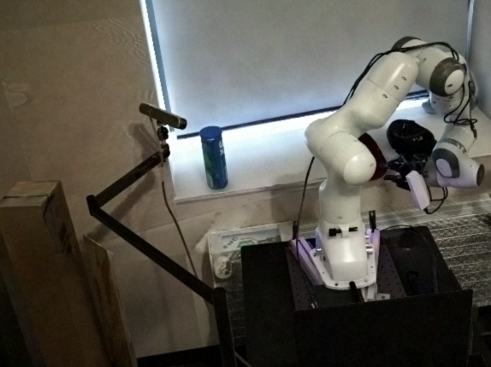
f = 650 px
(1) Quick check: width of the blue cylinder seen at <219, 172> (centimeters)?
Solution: Approximately 7 centimetres
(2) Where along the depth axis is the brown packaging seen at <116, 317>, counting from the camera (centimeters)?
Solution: Approximately 214 centimetres
